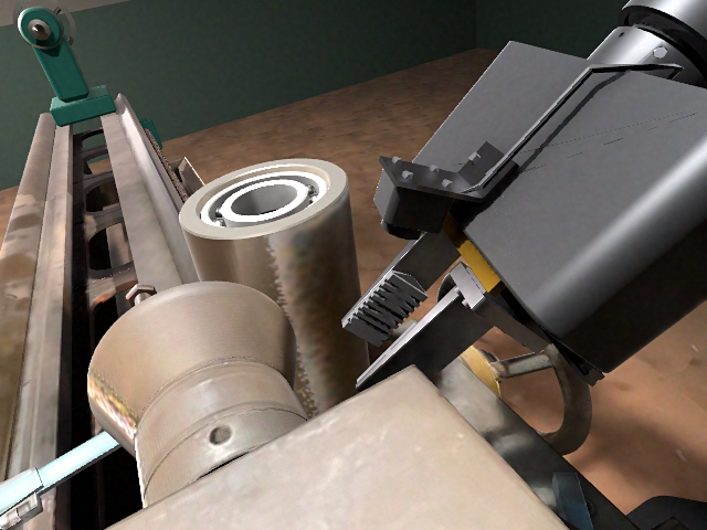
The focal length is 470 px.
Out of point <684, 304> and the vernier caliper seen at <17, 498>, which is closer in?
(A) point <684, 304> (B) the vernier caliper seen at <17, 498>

A

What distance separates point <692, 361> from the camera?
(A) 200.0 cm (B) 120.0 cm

B

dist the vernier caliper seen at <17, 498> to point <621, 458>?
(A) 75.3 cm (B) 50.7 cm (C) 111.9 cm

C

